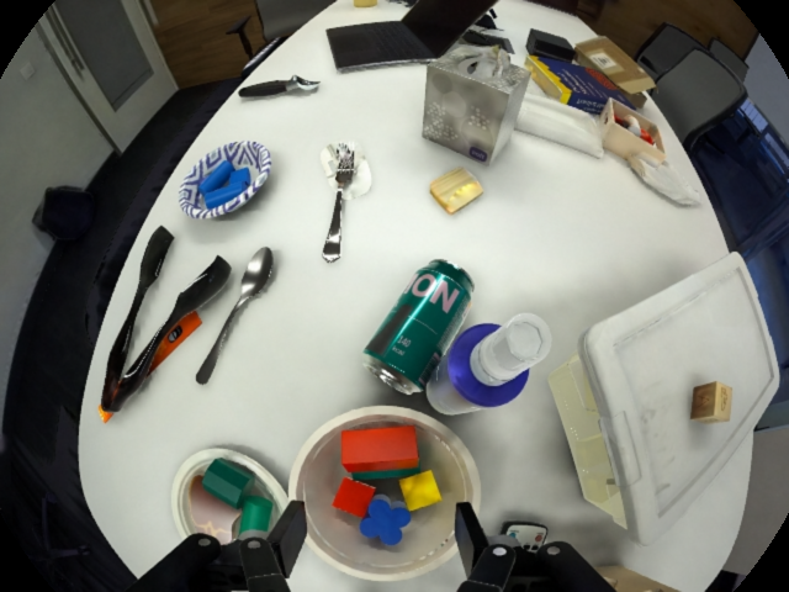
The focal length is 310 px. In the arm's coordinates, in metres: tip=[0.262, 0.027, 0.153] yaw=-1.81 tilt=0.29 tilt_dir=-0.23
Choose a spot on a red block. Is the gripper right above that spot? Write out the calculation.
Red block: at (356, 458)
Going straight down, the gripper lands at: (387, 475)
Offset right in the picture ≈ -0.023 m
Offset up in the picture ≈ 0.019 m
Picture right, in the arm's axes = (cos(yaw), sin(yaw)) = (cos(-1.81), sin(-1.81)) = (-0.237, -0.972)
Picture up, in the arm's axes = (-sin(yaw), cos(yaw)) = (0.972, -0.237)
Move = offset right × picture right + offset up × picture up = -0.023 × (-0.237, -0.972) + 0.019 × (0.972, -0.237) = (0.024, 0.018) m
New position = tip + move = (0.262, 0.027) + (0.024, 0.018) = (0.286, 0.045) m
Length of the move = √(0.024² + 0.018²) = 0.030 m
Lined up (within 0.02 m)? 0.030 ≥ 0.02, so no
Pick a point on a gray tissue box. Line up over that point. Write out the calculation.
Gray tissue box: at (467, 119)
Going straight down, the gripper lands at: (387, 475)
Offset right in the picture ≈ 0.105 m
Offset up in the picture ≈ 0.416 m
Picture right, in the arm's axes = (cos(yaw), sin(yaw)) = (cos(-1.81), sin(-1.81)) = (-0.237, -0.972)
Picture up, in the arm's axes = (-sin(yaw), cos(yaw)) = (0.972, -0.237)
Move = offset right × picture right + offset up × picture up = 0.105 × (-0.237, -0.972) + 0.416 × (0.972, -0.237) = (0.379, -0.201) m
New position = tip + move = (0.262, 0.027) + (0.379, -0.201) = (0.641, -0.174) m
Length of the move = √(0.379² + (-0.201)²) = 0.429 m
Lined up before moving (within 0.02 m)? 0.429 ≥ 0.02, so no
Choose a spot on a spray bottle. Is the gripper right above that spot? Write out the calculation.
Spray bottle: at (460, 382)
Going straight down, the gripper lands at: (387, 475)
Offset right in the picture ≈ 0.043 m
Offset up in the picture ≈ 0.069 m
Picture right, in the arm's axes = (cos(yaw), sin(yaw)) = (cos(-1.81), sin(-1.81)) = (-0.237, -0.972)
Picture up, in the arm's axes = (-sin(yaw), cos(yaw)) = (0.972, -0.237)
Move = offset right × picture right + offset up × picture up = 0.043 × (-0.237, -0.972) + 0.069 × (0.972, -0.237) = (0.057, -0.058) m
New position = tip + move = (0.262, 0.027) + (0.057, -0.058) = (0.319, -0.031) m
Length of the move = √(0.057² + (-0.058)²) = 0.081 m
Lined up (within 0.02 m)? 0.081 ≥ 0.02, so no
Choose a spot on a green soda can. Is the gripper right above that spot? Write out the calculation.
Green soda can: at (417, 342)
Going straight down, the gripper lands at: (387, 475)
Offset right in the picture ≈ 0.025 m
Offset up in the picture ≈ 0.113 m
Picture right, in the arm's axes = (cos(yaw), sin(yaw)) = (cos(-1.81), sin(-1.81)) = (-0.237, -0.972)
Picture up, in the arm's axes = (-sin(yaw), cos(yaw)) = (0.972, -0.237)
Move = offset right × picture right + offset up × picture up = 0.025 × (-0.237, -0.972) + 0.113 × (0.972, -0.237) = (0.104, -0.051) m
New position = tip + move = (0.262, 0.027) + (0.104, -0.051) = (0.366, -0.024) m
Length of the move = √(0.104² + (-0.051)²) = 0.116 m
Lined up (within 0.02 m)? 0.116 ≥ 0.02, so no
